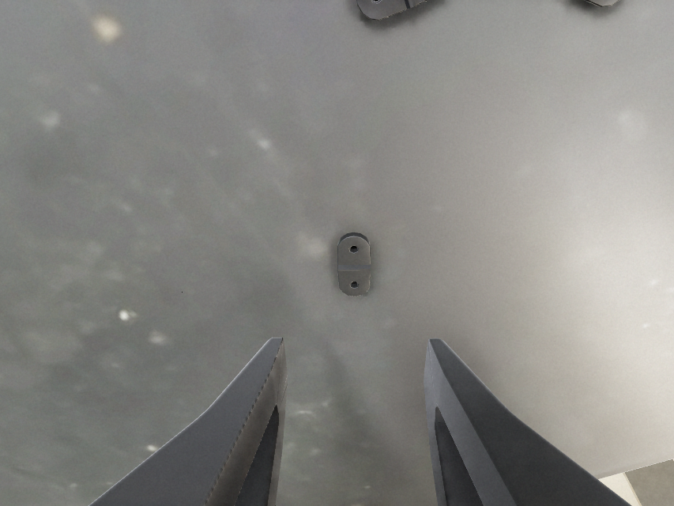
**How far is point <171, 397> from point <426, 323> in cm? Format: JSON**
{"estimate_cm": 10.2}

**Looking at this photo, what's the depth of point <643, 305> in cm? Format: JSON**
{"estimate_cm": 15.7}

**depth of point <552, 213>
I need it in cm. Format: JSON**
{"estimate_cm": 13.9}

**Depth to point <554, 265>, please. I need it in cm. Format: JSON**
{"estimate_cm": 14.9}

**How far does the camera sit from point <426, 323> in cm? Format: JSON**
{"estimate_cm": 16.3}

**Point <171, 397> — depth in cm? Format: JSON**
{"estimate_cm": 18.6}

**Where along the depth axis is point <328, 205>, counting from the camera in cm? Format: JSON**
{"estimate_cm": 14.0}

